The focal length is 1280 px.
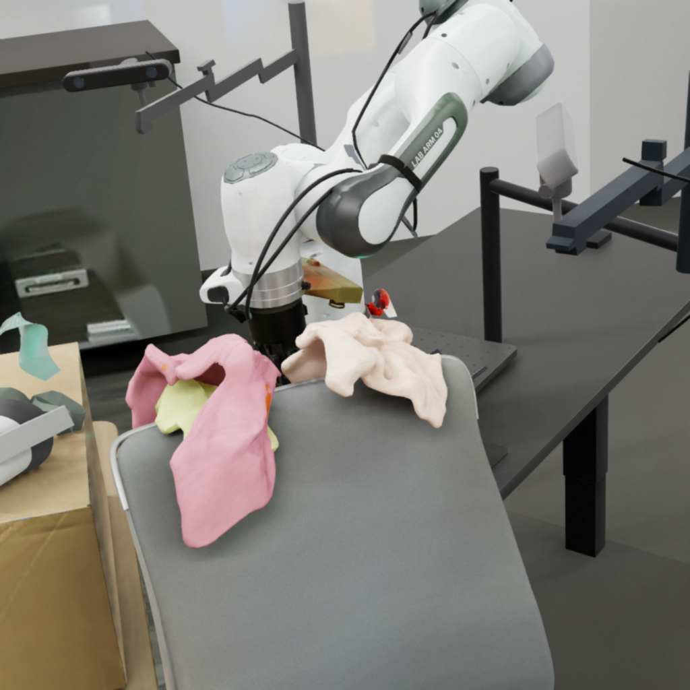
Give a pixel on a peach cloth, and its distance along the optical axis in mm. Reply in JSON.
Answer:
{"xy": [371, 350], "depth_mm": 1415}

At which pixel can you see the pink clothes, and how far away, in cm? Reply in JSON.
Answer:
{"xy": [215, 497], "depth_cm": 133.4}

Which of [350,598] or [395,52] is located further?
[395,52]

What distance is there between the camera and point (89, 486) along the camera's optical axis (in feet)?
4.817

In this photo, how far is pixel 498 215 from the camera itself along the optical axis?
2.118 m

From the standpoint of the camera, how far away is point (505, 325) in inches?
89.92

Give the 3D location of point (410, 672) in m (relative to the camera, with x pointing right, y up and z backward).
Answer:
(0.076, -0.384, -1.499)

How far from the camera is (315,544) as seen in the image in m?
1.443

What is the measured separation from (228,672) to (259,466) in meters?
0.236

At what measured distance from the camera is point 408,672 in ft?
4.917

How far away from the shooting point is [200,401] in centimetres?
140.7

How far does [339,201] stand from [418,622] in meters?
0.502

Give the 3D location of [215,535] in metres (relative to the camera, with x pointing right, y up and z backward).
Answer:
(-0.135, -0.200, -1.341)

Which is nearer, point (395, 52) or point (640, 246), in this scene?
point (395, 52)

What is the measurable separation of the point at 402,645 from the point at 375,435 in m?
0.248

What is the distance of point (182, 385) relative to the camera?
144.4 centimetres

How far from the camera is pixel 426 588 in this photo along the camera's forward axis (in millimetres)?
1482

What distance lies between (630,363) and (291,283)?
77.3 centimetres

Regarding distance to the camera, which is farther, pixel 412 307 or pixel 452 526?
pixel 412 307
